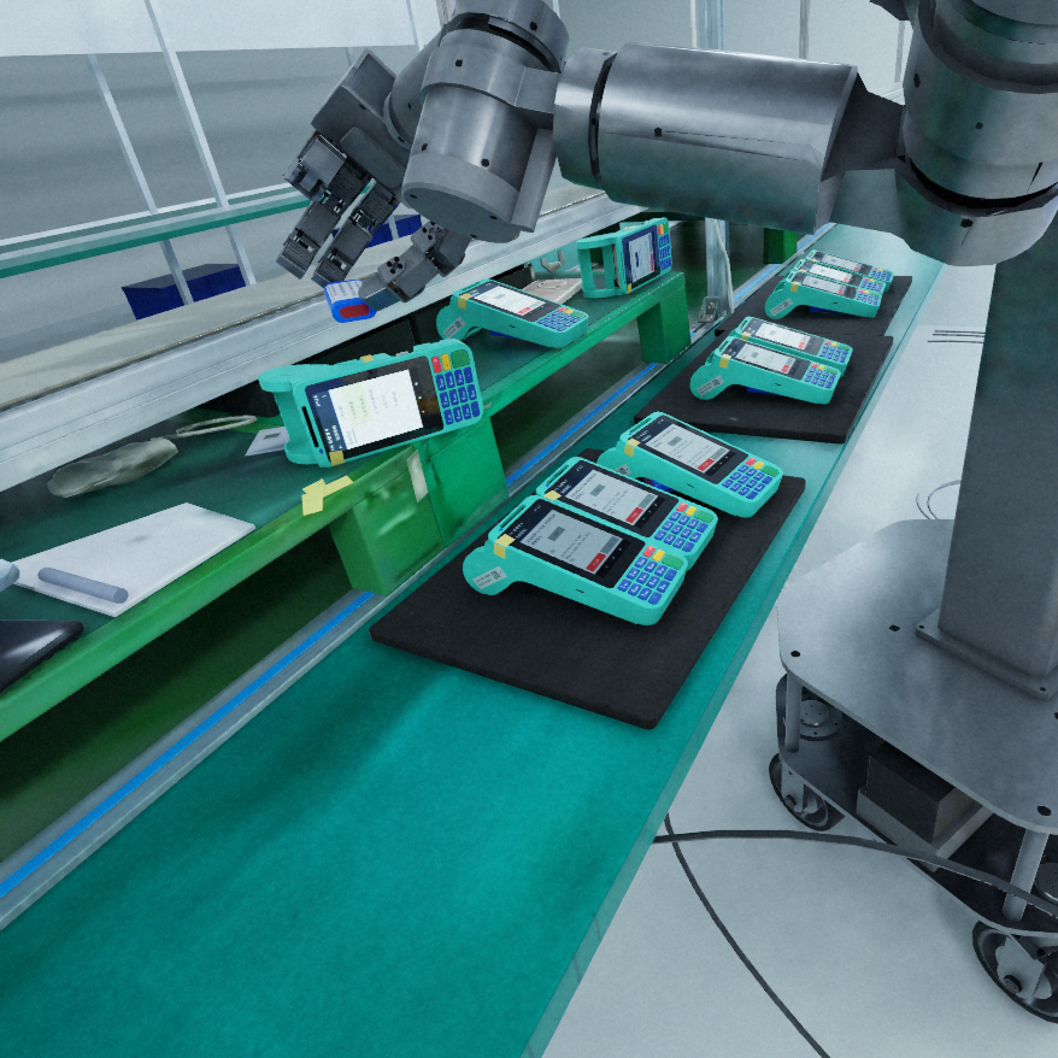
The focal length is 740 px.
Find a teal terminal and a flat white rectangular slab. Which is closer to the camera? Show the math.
Teal terminal: pixel (493, 305), depth: about 84.2 cm
Flat white rectangular slab: pixel (135, 558), depth: about 50.6 cm
Depths: 50.6 < 84.2
Closer: flat white rectangular slab
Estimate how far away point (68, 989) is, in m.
0.371
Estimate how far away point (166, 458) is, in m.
0.655
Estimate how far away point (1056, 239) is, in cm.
67.1
